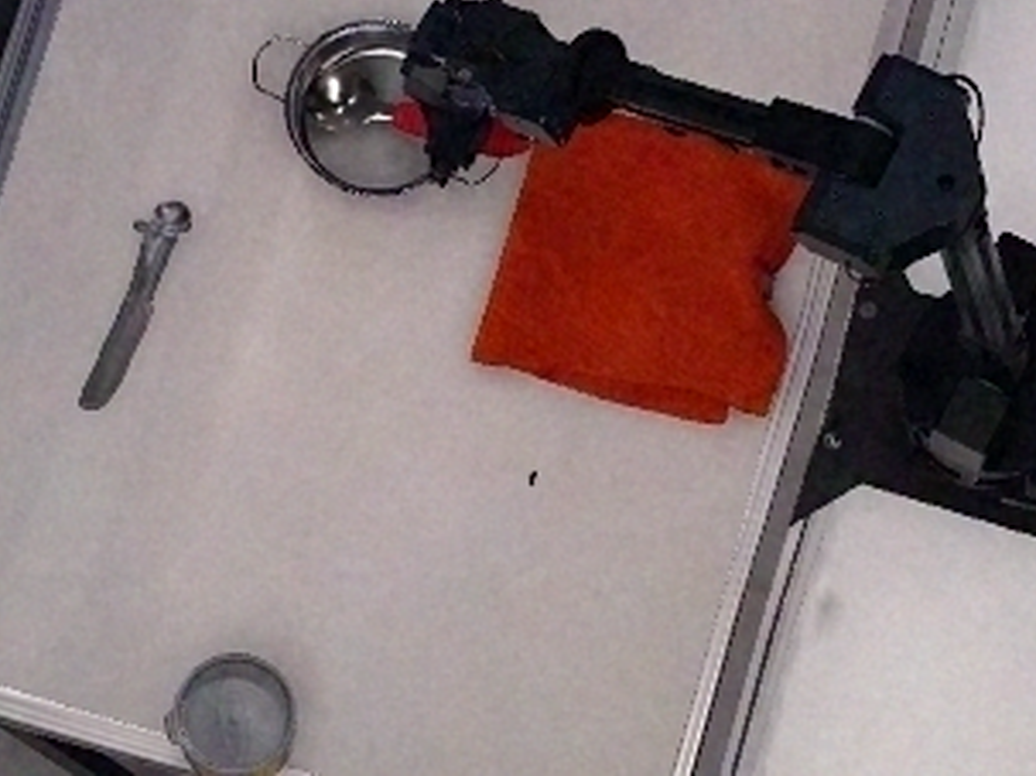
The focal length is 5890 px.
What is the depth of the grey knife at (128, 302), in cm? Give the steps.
Physical size ≈ 12.5 cm
Edge pixels: (82, 409), (172, 202)
Apparent size = sqrt((172 - 82)^2 + (409 - 202)^2) = 226 px
Depth = focal length * physical size / apparent size = 5890 * 12.5 / 226 = 325.8 cm
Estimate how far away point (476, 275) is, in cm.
321.7
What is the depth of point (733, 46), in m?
3.256
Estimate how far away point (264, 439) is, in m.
3.189
